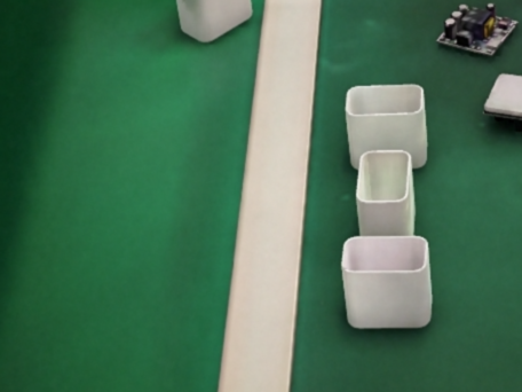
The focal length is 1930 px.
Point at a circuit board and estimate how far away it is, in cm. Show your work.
Location: (465, 29)
Edges: (448, 19), (509, 34)
Size in the image = √((509 − 448)² + (34 − 19)²) = 63 px
Real size ≈ 4.0 cm
Distance = focal length × real size ÷ size in the image = 1930 × 4.0 ÷ 63 = 122.5 cm
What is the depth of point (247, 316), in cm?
105.6
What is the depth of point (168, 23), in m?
1.286
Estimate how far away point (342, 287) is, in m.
1.075
